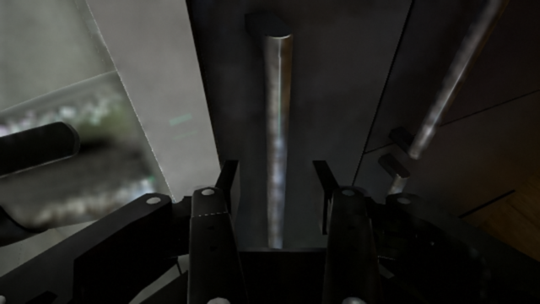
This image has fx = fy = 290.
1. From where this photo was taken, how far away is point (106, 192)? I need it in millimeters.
About 264 mm.
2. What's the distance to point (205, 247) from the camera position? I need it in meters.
Approximately 0.070 m.
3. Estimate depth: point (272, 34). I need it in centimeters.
Looks like 14.0 cm.
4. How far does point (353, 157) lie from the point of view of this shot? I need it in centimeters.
About 31.3 cm from the camera.
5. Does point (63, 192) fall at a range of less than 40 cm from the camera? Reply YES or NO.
YES
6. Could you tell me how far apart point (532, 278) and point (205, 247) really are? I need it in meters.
Looks like 0.076 m.
